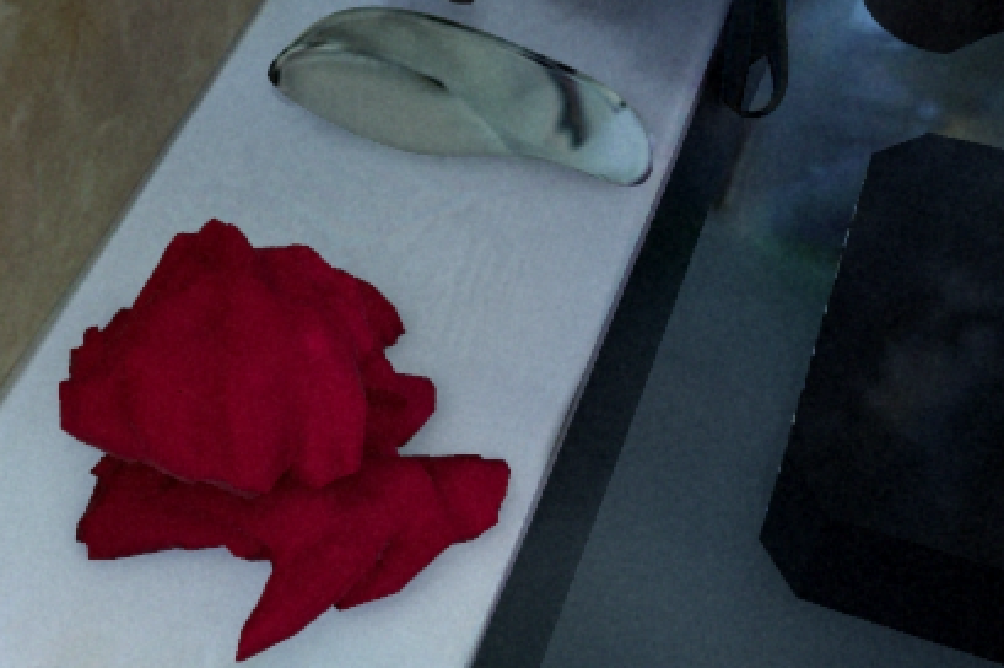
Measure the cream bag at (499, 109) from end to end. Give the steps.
Physical size ~ 30.6 cm
Edges: (292, 40), (652, 160)
Size in pixels = sqrt((652 - 292)**2 + (160 - 40)**2) = 379 px
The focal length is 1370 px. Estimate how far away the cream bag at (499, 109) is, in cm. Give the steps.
Depth = focal length * physical size / size in pixels = 1370 * 30.6 / 379 = 110.6 cm
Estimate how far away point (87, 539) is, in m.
0.93
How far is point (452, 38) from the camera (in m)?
1.05
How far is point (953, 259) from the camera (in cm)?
167.6
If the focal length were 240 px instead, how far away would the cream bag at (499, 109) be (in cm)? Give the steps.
Depth = focal length * physical size / size in pixels = 240 * 30.6 / 379 = 19.4 cm
